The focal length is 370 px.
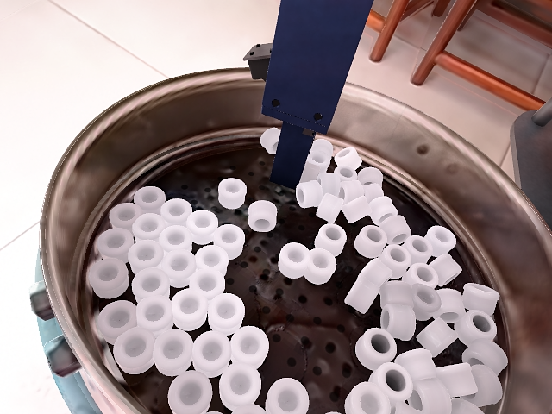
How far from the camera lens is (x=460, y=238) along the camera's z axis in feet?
1.096

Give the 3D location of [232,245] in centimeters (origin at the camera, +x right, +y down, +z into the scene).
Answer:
(-3.2, 2.8, 27.4)

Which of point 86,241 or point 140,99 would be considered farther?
point 140,99

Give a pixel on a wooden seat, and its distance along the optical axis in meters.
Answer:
(523, 25), 1.049 meters

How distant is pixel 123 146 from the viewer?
11.21 inches

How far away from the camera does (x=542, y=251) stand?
25.3 centimetres

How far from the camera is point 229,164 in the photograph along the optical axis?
0.358 meters

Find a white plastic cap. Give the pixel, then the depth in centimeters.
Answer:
(228, 192), 30.9 centimeters

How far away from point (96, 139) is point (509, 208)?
0.306m

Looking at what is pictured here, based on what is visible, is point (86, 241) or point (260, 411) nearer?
point (260, 411)

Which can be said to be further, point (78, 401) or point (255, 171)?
point (255, 171)

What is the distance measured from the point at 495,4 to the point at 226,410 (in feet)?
4.159

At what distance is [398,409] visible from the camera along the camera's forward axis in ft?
0.694

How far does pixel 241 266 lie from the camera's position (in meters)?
0.282

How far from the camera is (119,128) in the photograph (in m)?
0.270

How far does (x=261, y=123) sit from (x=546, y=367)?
29.1 centimetres

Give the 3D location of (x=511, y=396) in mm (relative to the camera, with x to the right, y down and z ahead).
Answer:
(145, 117, 229)

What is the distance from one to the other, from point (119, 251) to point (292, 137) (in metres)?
0.156

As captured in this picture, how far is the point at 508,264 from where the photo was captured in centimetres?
28.5
